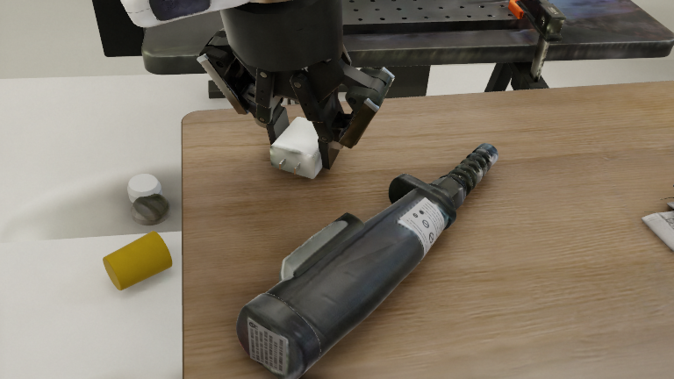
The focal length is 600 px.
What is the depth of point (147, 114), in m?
1.784
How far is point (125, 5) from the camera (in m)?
0.298
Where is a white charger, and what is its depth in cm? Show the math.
Pixel: (304, 160)
Edges: (277, 138), (320, 153)
Apparent span = √((320 - 277)² + (153 - 138)²) = 46 px
Actual span ≈ 3.7 cm
Depth = focal length · actual span / apparent span = 600 · 3.7 / 46 = 48.3 cm
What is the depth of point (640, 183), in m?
0.489
